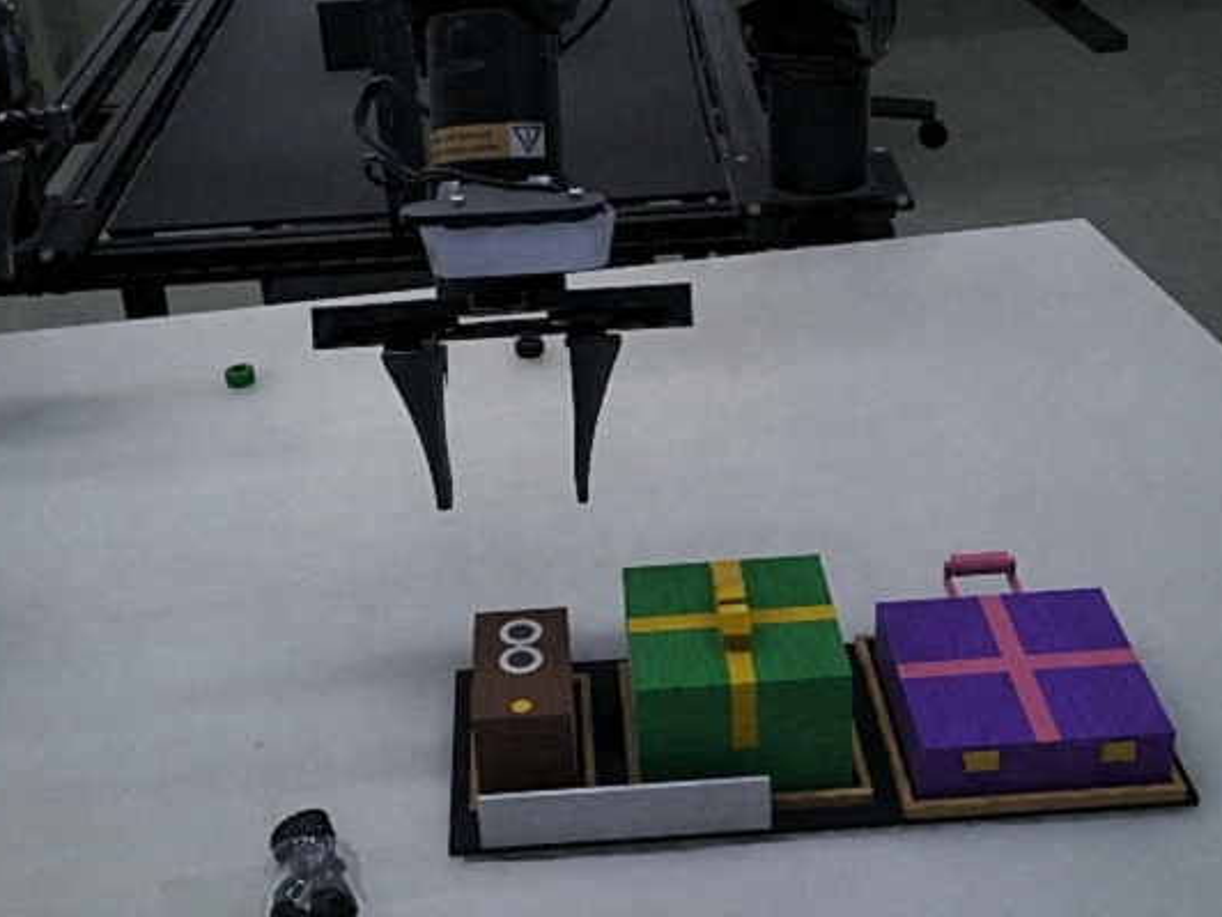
open gripper how much for the case at pixel <1092, 704>, in centimetres? Tell me briefly.
Maybe 11 cm.

How far off is the tray at pixel <726, 805> from whoever took this picture, in centimetres? Tell me briefly.
Roughly 72 cm from the viewpoint.

How wide is the cube at pixel <701, 621>, so I know how far to open the claw, in centimetres? Tell me briefly.
Just about 9 cm.

